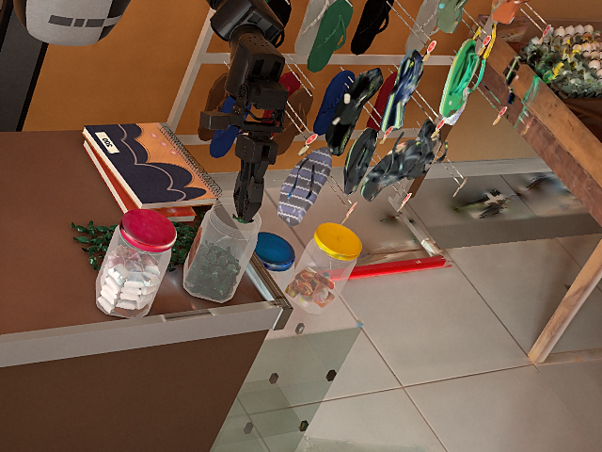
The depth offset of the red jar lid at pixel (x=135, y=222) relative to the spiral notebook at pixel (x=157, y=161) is -0.5 metres.
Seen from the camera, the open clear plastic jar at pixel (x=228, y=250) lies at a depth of 2.8 metres.
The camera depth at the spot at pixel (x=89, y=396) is 2.8 metres.
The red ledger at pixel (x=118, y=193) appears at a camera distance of 3.0 metres.
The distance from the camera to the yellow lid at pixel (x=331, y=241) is 3.2 metres.
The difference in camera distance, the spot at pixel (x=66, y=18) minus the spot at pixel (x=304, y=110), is -1.0 metres.
